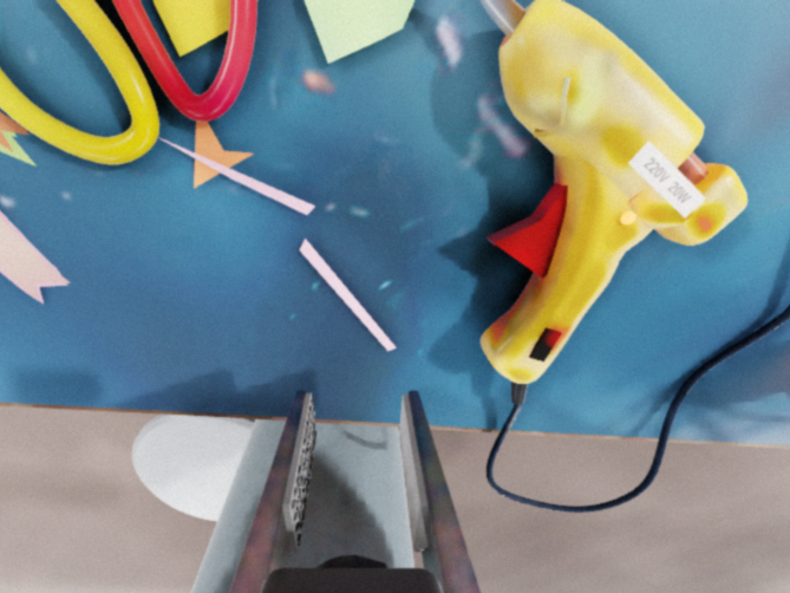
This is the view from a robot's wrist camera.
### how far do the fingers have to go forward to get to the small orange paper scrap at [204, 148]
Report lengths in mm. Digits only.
41

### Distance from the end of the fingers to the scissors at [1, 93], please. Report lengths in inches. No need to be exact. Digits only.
7

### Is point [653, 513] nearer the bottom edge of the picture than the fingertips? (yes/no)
Yes.

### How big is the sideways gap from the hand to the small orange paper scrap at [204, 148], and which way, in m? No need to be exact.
left: 0.06

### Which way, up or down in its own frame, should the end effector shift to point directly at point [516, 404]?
down

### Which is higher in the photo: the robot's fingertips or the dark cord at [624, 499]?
The robot's fingertips.

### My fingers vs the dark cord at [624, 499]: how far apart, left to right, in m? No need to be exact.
right: 0.16

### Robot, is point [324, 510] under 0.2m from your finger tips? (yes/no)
Yes.

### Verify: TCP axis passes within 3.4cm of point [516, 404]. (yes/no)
No.

